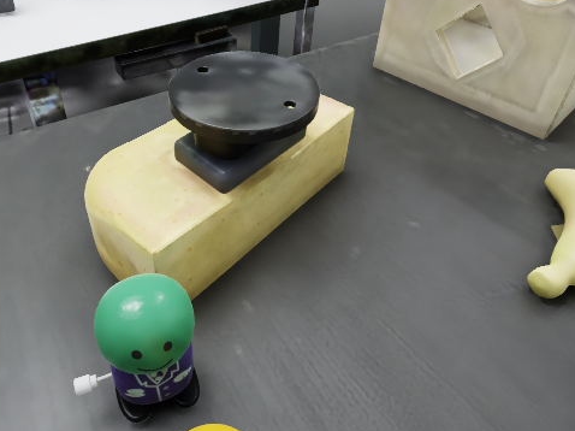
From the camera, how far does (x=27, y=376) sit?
20.7 cm

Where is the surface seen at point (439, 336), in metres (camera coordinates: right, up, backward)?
(0.067, -0.053, -0.237)

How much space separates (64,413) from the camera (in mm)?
198

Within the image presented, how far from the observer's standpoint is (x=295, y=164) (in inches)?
10.19

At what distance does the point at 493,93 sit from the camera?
1.178 ft

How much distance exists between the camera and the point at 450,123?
0.362 m

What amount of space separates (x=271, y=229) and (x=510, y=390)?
0.130 meters

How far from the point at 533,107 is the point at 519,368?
0.191m

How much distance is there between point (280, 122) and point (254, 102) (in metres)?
0.018

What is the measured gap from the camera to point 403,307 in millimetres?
247

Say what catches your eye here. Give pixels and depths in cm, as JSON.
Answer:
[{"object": "yellow block", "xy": [183, 196], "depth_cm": 22.1}, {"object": "wooden shape sorter cube", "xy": [499, 42], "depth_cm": 33.8}]

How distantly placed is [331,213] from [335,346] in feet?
0.273

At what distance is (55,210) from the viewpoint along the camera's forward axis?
0.899 ft

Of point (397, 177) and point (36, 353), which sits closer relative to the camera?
point (36, 353)

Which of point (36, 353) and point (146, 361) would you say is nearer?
point (146, 361)

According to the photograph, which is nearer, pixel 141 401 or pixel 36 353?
pixel 141 401

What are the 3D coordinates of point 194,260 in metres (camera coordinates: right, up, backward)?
(-0.042, -0.019, -0.223)

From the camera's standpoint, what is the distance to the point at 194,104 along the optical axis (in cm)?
21.5
